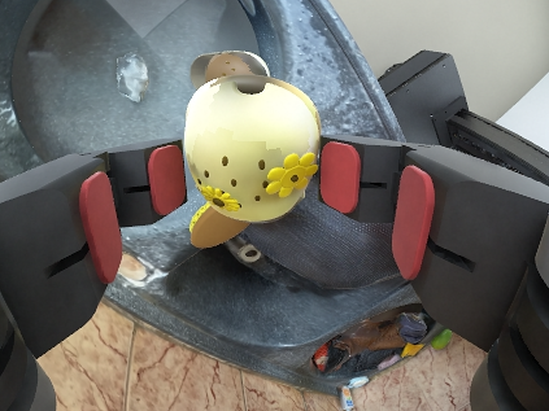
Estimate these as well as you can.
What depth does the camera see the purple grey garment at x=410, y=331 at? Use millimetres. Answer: 816
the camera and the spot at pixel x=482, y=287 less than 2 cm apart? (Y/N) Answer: N
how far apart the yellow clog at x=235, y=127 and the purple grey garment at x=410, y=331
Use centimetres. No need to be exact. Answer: 98
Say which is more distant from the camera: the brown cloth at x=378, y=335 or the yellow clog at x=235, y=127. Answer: brown cloth
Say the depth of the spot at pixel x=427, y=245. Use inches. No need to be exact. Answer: 3
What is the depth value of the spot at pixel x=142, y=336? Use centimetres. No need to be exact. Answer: 44
